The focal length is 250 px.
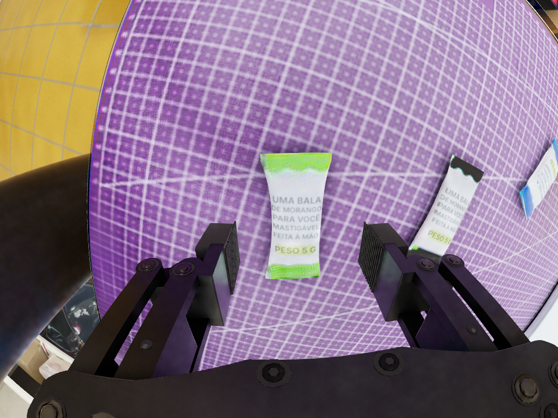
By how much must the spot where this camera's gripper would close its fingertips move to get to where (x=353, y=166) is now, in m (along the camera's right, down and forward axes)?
(0.026, -0.031, 0.021)

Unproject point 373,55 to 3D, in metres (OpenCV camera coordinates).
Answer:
(0.042, -0.068, 0.088)

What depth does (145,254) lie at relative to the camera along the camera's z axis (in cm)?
12.2

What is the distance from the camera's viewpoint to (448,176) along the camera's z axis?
0.100 m

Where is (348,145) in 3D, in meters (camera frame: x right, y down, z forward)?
(0.031, -0.028, 0.102)

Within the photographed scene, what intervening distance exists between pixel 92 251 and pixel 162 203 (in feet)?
0.225

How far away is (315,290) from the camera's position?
5.08 inches

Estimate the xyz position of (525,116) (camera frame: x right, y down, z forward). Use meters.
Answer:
(0.157, -0.059, 0.091)

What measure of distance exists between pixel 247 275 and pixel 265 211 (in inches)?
1.49

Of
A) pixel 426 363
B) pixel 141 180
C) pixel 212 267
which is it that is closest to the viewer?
pixel 426 363

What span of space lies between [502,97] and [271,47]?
0.436 ft

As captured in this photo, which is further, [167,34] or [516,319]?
[516,319]

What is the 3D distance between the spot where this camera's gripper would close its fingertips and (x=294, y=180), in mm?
27

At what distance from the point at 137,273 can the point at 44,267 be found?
0.481 feet

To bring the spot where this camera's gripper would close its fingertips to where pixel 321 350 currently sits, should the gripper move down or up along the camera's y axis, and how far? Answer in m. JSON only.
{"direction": "down", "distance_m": 0.086}

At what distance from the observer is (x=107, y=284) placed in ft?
0.430

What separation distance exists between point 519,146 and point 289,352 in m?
0.207

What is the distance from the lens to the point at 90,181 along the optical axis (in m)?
0.107

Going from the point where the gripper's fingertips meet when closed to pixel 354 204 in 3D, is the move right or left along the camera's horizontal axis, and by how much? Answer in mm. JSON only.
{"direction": "right", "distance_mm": 28}

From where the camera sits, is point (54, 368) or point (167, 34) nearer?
point (167, 34)

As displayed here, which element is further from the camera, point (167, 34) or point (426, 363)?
point (167, 34)

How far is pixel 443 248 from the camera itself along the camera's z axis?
109mm

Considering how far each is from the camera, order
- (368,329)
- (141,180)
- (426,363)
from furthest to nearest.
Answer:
1. (368,329)
2. (141,180)
3. (426,363)

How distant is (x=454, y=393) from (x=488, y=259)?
0.162 meters

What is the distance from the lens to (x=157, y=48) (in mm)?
86

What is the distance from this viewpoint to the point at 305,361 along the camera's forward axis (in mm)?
30

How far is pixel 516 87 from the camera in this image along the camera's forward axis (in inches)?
3.37
